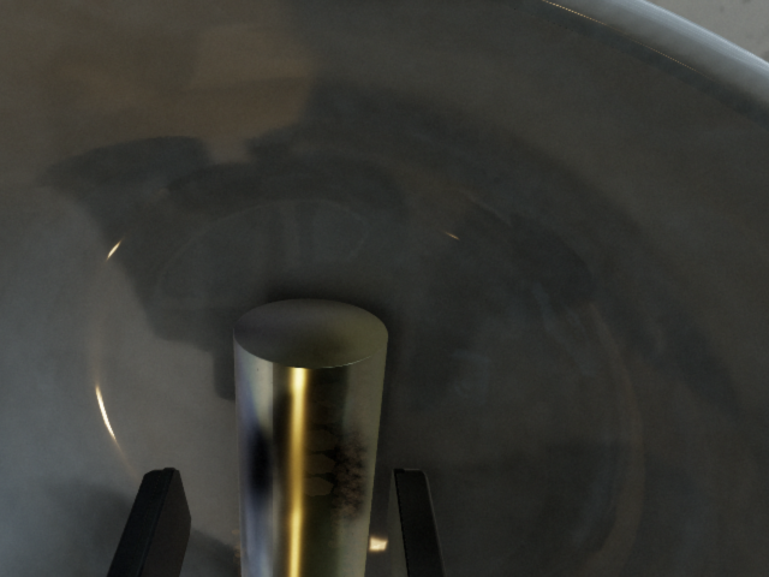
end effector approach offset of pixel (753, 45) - 0.063 meters
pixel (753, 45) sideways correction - 0.109 meters to the right
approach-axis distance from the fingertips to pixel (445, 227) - 0.026 meters
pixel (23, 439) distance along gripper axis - 0.021 meters
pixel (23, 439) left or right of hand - left
